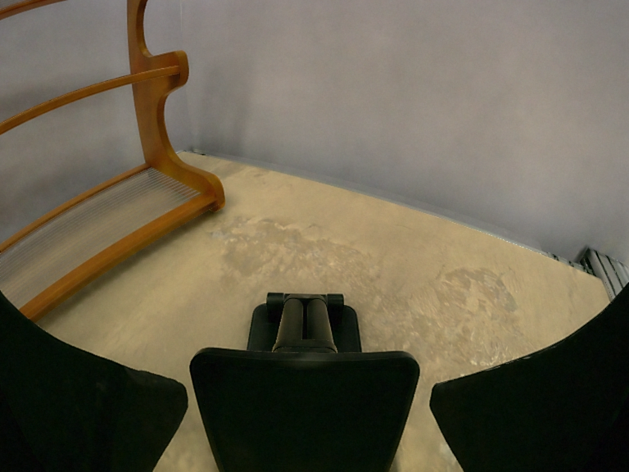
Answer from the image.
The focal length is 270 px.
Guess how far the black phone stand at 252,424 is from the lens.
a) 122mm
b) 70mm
b)
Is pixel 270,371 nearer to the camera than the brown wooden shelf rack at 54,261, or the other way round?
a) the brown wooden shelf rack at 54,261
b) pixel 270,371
b)
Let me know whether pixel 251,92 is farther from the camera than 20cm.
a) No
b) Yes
b)
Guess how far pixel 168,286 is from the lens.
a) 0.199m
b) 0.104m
a)
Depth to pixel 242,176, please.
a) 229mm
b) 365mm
b)
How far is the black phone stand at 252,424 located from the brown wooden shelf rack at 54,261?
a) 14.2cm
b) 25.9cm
b)
